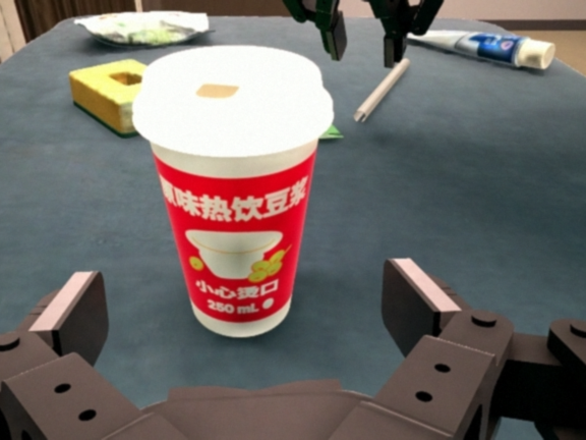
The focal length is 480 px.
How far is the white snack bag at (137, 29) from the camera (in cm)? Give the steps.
Real size ~ 16.5 cm
Endpoints: (87, 31), (208, 27)
Size in the image = sqrt((208 - 87)**2 + (31 - 27)**2) = 121 px
Distance = focal length * real size / size in the image = 480 * 16.5 / 121 = 65.5 cm
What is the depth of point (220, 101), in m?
0.16
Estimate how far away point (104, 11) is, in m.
1.17
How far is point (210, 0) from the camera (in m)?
1.37
